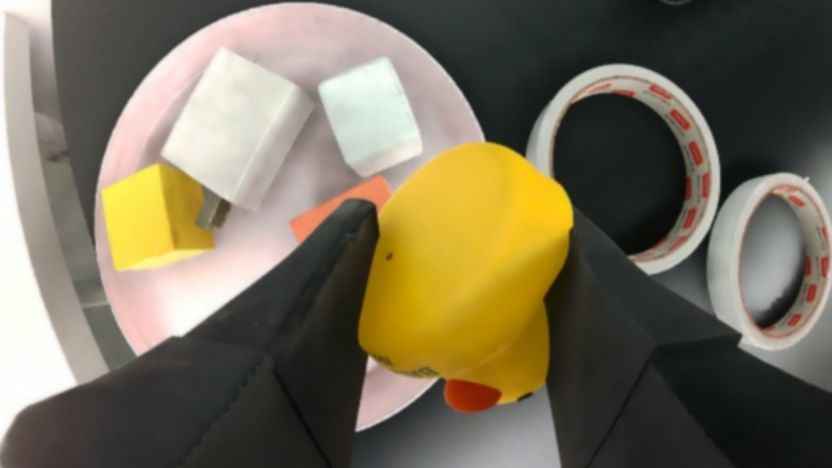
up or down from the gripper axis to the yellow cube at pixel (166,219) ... Down
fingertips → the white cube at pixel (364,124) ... 68 mm
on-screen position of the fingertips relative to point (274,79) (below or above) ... Below
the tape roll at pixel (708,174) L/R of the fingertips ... Right
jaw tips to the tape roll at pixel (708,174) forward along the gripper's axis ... 76 mm
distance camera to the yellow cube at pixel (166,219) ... 129 mm
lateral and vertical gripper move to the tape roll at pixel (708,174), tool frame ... 116 mm right and 22 mm down
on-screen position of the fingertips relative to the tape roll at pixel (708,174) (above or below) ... Below
